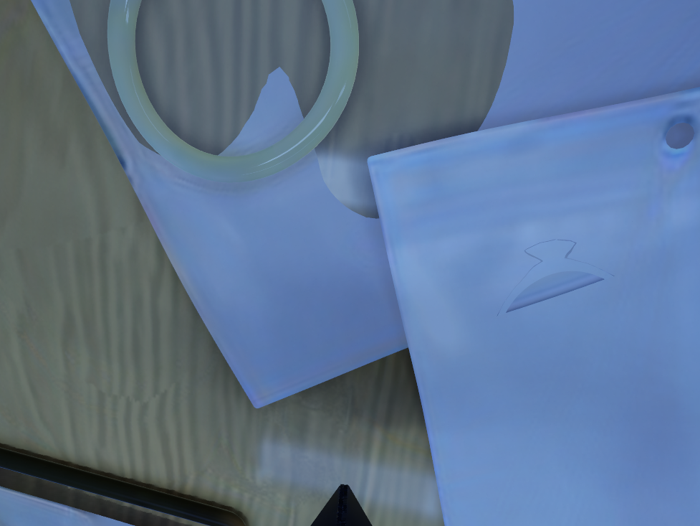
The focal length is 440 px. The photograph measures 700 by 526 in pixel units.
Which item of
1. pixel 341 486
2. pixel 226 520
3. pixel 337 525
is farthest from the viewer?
pixel 226 520

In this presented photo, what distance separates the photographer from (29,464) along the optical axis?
17.3 cm

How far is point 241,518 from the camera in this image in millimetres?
169

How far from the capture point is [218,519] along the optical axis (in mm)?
165

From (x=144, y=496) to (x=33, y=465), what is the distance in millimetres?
47

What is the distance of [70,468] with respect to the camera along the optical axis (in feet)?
0.572

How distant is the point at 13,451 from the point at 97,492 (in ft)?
0.135

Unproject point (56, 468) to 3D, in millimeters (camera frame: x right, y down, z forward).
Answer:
(-115, 82, 173)

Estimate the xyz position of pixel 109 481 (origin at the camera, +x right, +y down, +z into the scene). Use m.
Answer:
(-0.094, 0.086, 0.172)

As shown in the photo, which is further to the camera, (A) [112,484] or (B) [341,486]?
(A) [112,484]

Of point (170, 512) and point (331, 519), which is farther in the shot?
point (170, 512)

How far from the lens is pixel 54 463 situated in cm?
17.5

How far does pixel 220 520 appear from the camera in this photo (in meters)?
0.165

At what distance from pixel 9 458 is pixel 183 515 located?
74mm

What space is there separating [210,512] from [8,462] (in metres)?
0.083

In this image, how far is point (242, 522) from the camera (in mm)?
168

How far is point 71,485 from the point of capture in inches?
6.74
